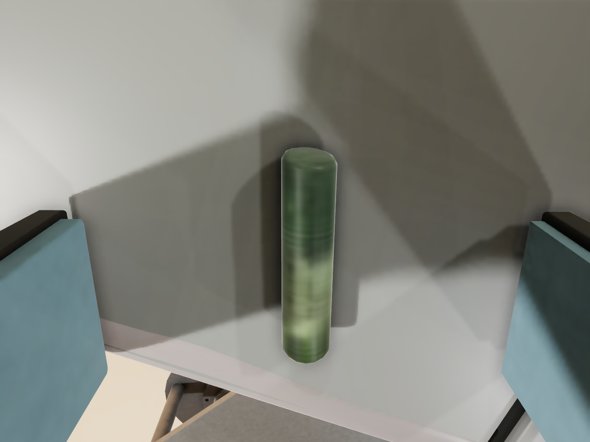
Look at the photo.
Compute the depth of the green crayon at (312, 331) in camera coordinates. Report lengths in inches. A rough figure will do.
about 3 inches

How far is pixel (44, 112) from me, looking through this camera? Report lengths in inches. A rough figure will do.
about 3 inches

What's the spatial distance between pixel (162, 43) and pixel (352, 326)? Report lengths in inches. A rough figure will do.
about 2 inches

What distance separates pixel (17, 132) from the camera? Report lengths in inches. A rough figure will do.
about 3 inches

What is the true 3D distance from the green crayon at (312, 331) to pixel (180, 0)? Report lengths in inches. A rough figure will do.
about 2 inches

